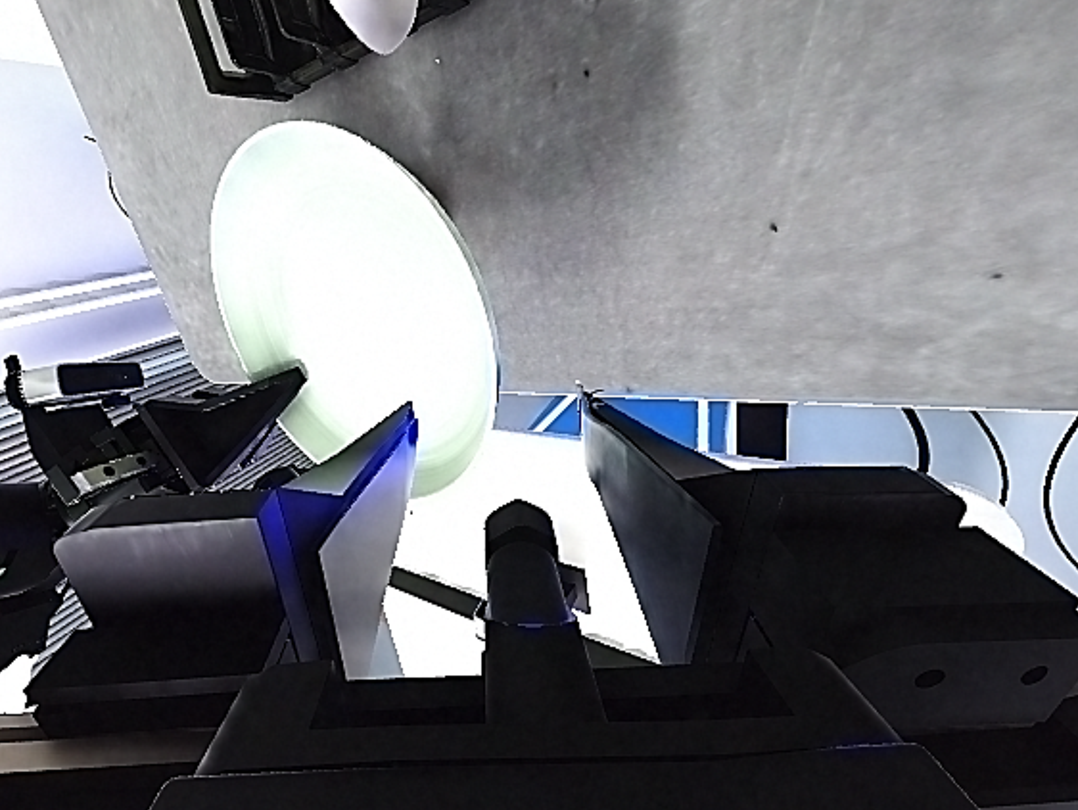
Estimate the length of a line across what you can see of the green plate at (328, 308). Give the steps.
True span ≈ 19.4 cm
Opposite edges: (266, 128), (448, 493)
Span in the image = √((448 − 266)² + (493 − 128)²) = 408 px
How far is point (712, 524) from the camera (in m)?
0.066
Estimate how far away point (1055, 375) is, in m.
0.238
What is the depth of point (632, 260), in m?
0.328
